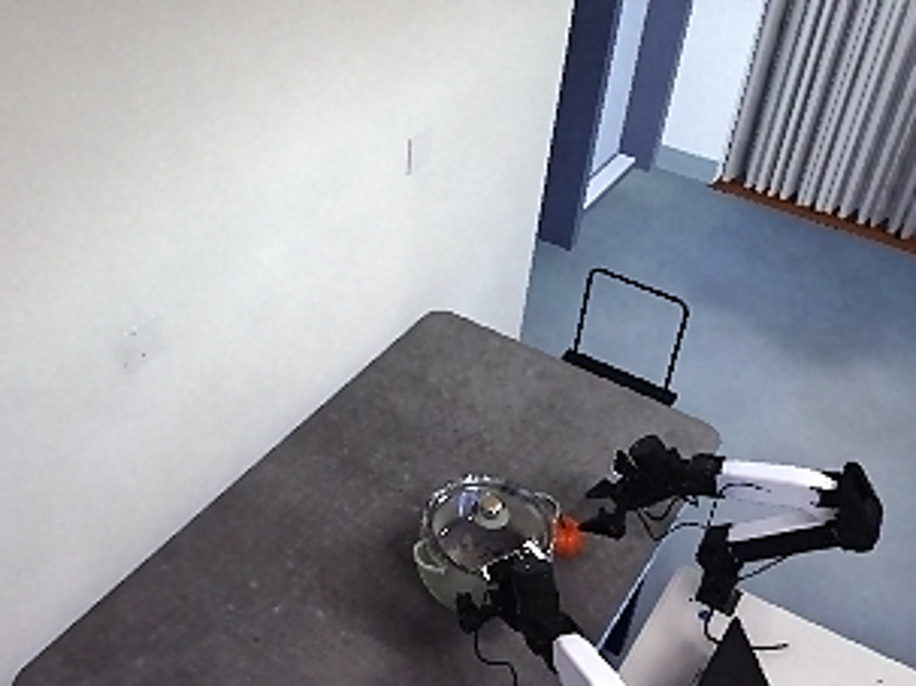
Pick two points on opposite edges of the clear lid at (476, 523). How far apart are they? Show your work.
Actual span ≈ 23.2 cm
Edges: (426, 534), (546, 508)
Span in pixels = √((546 - 426)² + (534 - 508)²) = 123 px
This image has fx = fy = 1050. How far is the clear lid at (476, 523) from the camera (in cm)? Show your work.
Distance = focal length × actual span / span in pixels = 1050 × 23.2 / 123 = 198.0 cm
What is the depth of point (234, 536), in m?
2.035
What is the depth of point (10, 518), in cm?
161.8
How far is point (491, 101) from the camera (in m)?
2.515
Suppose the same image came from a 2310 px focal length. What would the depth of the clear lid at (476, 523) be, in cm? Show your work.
Distance = focal length × actual span / span in pixels = 2310 × 23.2 / 123 = 435.7 cm
